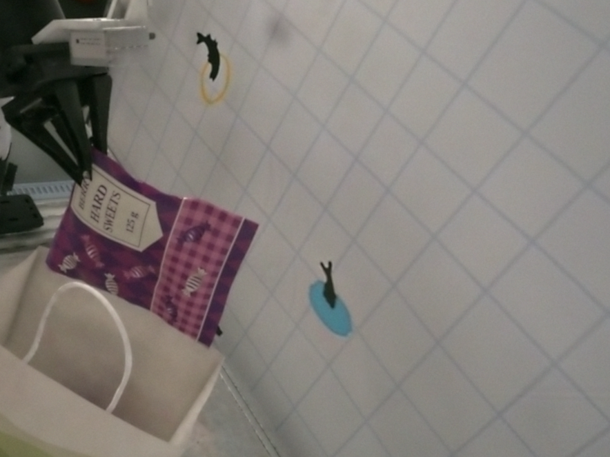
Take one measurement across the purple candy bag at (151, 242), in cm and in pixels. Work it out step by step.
Physical size ≈ 14.4 cm
Edges: (69, 202), (232, 282)
Size in pixels = sqrt((232 - 69)^2 + (282 - 202)^2) = 182 px
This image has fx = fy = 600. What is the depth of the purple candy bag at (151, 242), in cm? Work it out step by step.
Distance from the camera = focal length * physical size / size in pixels = 600 * 14.4 / 182 = 47.5 cm
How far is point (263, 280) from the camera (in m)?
0.89
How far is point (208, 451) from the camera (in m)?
0.79
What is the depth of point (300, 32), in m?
0.79
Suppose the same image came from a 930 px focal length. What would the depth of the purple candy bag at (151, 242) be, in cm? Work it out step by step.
Distance from the camera = focal length * physical size / size in pixels = 930 * 14.4 / 182 = 73.6 cm
